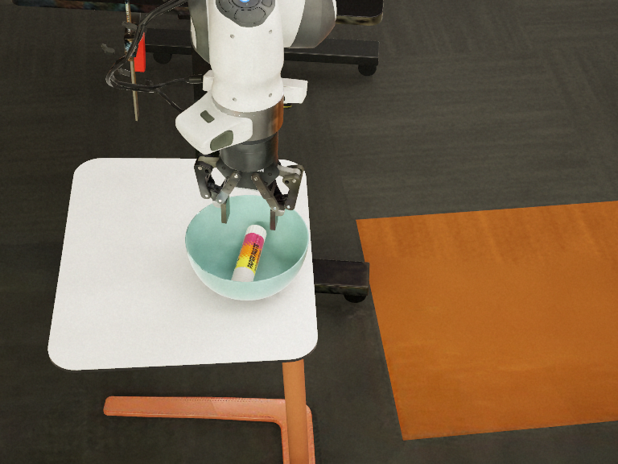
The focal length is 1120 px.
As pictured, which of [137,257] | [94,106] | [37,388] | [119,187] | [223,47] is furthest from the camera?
[94,106]

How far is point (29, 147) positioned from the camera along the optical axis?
272.9 cm

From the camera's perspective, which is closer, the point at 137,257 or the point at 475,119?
the point at 137,257

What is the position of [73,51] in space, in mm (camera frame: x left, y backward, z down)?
(633, -3012, -483)

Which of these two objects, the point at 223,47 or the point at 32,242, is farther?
the point at 32,242

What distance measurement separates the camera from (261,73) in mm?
1297

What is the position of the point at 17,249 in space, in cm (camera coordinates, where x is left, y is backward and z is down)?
(64.6, -248.1, 3.8)

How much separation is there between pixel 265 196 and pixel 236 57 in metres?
0.237

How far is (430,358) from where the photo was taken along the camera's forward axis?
2.288 meters

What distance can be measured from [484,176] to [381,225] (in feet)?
1.020

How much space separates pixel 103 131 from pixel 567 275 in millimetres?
1175

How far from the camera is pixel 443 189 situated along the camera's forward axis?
2.656 metres

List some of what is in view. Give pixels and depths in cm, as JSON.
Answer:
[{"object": "multicoloured glue stick", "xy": [251, 253], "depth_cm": 156.0}]

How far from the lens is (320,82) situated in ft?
9.654

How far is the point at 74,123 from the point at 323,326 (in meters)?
0.896

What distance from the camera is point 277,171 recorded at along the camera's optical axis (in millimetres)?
1434

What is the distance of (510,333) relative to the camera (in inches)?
92.23

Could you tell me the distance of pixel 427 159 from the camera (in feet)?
8.970
